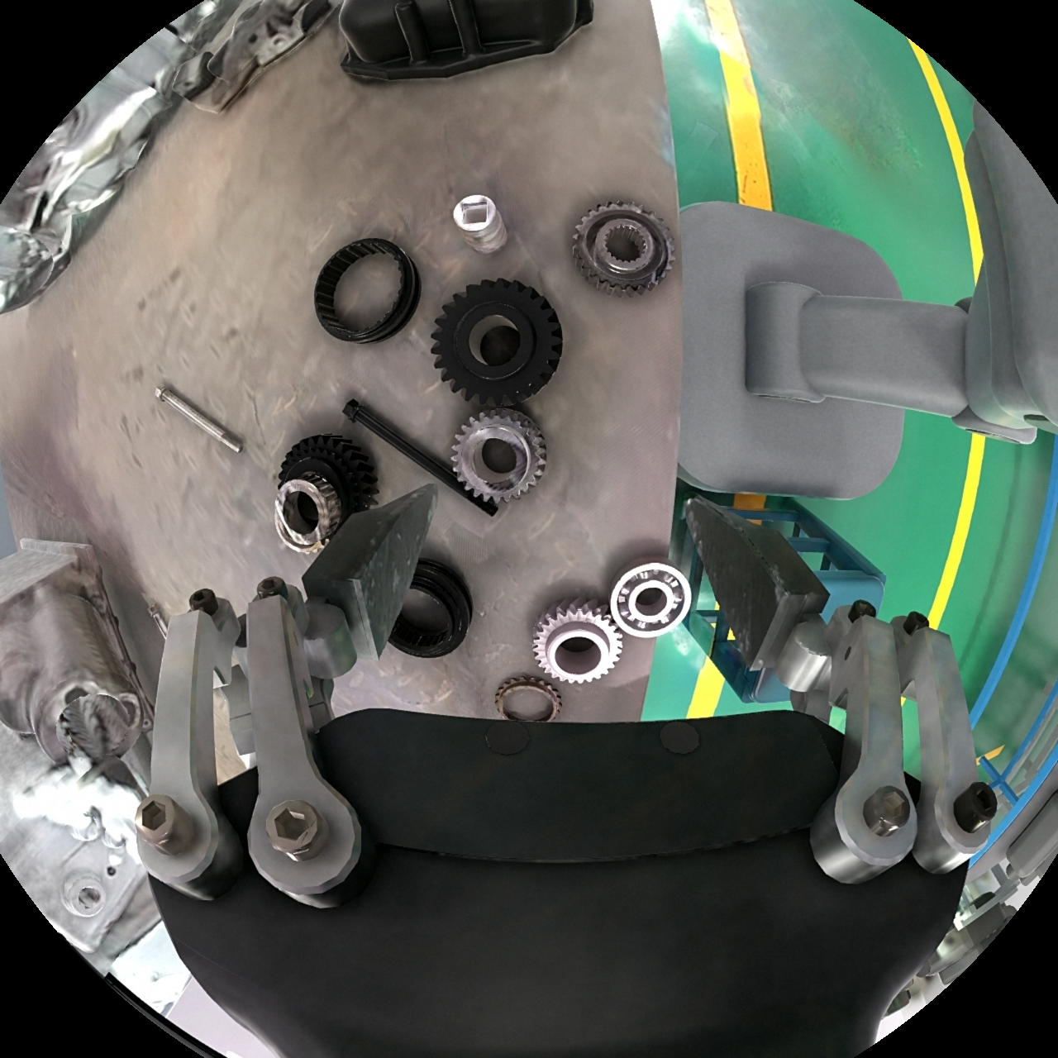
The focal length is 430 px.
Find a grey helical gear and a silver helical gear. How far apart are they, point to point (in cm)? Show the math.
Grey helical gear: at (570, 621), depth: about 26.0 cm
Silver helical gear: at (518, 479), depth: about 22.4 cm
Gap in the image plane: about 8.9 cm
Depth gap = 26.0 - 22.4 = 3.6 cm
Total distance = sqrt(gap in the image plane^2 + depth gap^2) = sqrt(8.9^2 + 3.6^2) = 9.6 cm
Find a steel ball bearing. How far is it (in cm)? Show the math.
Position in the image: (659, 569)
Edges: (613, 617), (683, 575)
Span in the image = sqrt((683 - 613)^2 + (617 - 575)^2) = 82 px
Real span: about 5.1 cm
Distance from the camera = focal length * real span / span in the image = 430 * 5.1 / 82 = 26.7 cm
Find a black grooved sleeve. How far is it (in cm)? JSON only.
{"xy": [438, 576], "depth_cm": 25.6}
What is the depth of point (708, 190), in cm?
74.0
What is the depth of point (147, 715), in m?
0.347
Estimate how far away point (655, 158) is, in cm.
18.6
